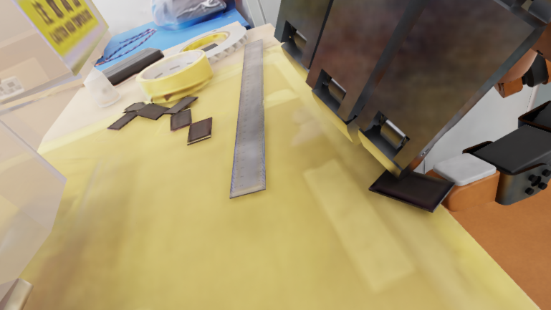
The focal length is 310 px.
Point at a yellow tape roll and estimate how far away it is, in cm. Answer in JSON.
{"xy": [188, 78], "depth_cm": 35.4}
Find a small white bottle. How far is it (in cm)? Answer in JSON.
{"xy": [102, 97], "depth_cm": 41.1}
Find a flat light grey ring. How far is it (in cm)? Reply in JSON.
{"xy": [225, 49], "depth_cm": 42.2}
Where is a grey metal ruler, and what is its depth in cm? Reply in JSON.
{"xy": [251, 120], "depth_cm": 27.8}
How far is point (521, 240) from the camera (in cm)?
63.4
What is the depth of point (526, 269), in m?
0.592
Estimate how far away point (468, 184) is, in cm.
16.3
